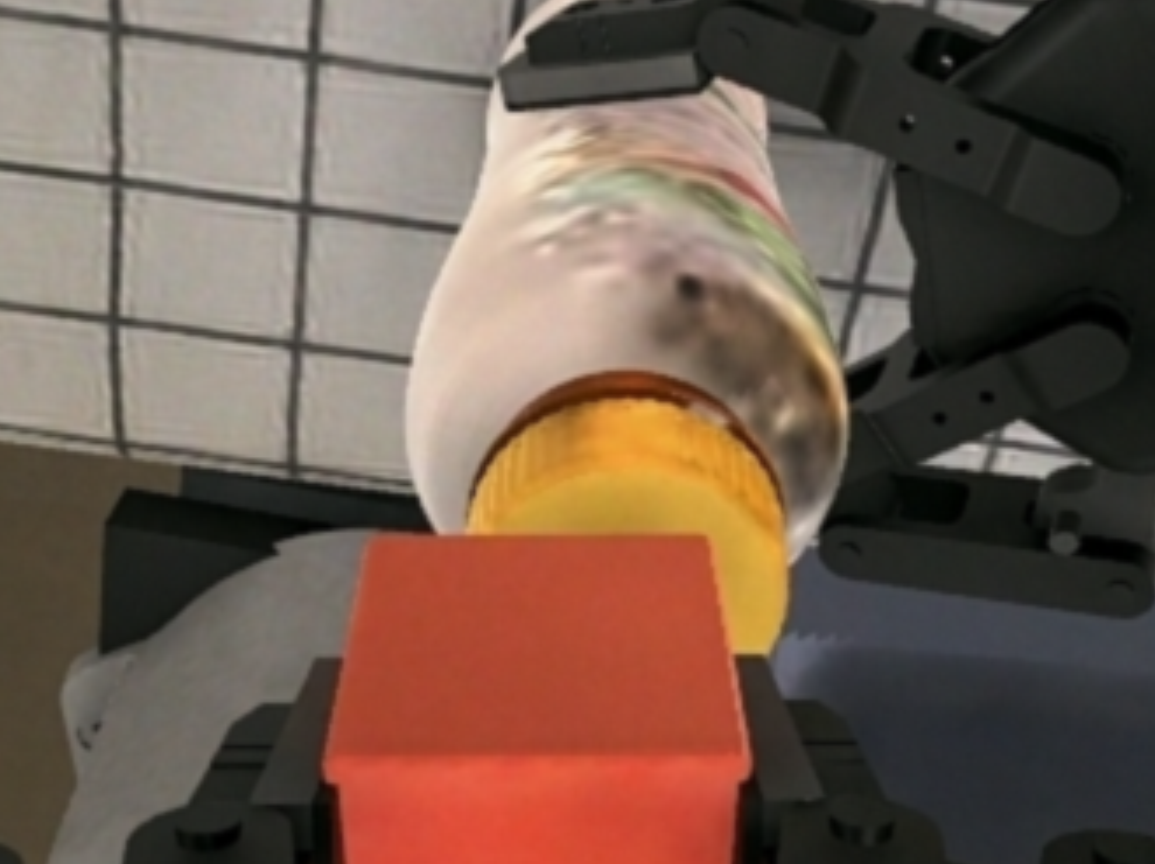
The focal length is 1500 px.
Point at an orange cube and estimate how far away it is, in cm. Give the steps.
Location: (512, 830)
Edge pixels: (339, 792), (737, 792)
Apparent size = 737 - 339 = 398 px
True size ≈ 3.3 cm
Distance = focal length · true size / apparent size = 1500 · 3.3 / 398 = 12.4 cm
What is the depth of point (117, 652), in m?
0.426
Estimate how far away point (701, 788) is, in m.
0.123
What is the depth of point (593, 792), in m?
0.123
